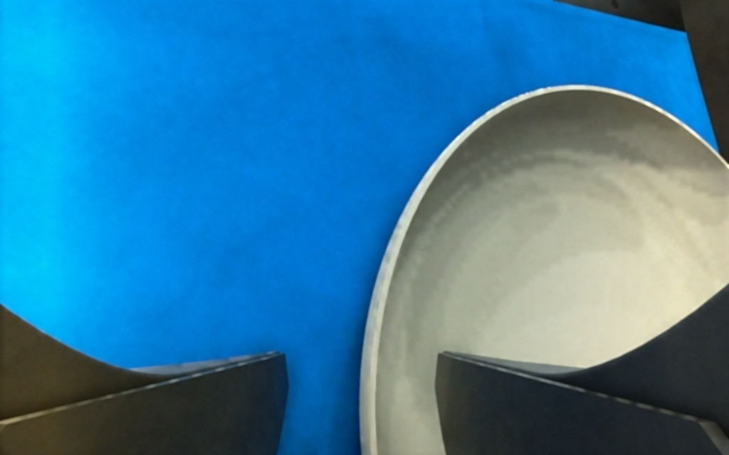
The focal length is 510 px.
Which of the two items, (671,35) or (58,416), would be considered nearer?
(58,416)

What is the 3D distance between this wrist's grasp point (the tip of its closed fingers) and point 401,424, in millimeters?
27

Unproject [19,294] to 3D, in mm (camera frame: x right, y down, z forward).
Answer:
(-73, 14, 108)

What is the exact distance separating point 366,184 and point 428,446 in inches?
3.01

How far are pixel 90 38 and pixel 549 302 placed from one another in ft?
0.51

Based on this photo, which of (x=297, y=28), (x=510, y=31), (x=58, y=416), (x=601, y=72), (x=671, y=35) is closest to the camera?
(x=58, y=416)

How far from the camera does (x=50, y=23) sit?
0.404 ft

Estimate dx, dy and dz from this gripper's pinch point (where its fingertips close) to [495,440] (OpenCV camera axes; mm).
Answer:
(19, -3, -48)

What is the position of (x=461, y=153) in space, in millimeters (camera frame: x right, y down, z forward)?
(29, -22, 150)

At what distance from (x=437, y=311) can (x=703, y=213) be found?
0.432 feet

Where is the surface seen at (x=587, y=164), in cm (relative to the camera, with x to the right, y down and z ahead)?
(8.4, -2.4, 19.1)

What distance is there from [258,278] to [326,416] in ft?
0.13

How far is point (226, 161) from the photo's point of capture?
13.5cm

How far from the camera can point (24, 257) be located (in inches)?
4.32

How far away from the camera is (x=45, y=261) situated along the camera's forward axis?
111 mm

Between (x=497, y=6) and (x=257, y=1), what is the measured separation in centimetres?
9.8

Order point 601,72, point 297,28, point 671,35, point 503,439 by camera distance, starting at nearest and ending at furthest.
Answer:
point 503,439
point 297,28
point 601,72
point 671,35

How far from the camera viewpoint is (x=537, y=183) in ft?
0.59

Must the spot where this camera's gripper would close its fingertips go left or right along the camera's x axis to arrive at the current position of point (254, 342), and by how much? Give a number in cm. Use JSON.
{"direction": "left", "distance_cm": 2.7}

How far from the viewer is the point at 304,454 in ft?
0.41

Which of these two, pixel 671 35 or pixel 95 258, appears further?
pixel 671 35

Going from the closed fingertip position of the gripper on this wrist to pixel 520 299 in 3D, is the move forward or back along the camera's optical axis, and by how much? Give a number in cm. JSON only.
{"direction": "forward", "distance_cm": 4.7}

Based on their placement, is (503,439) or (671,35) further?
(671,35)

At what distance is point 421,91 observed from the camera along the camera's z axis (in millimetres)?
170

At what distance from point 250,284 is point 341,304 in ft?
0.09

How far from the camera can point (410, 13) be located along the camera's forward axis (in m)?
0.18

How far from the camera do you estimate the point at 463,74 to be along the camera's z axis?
0.18 meters
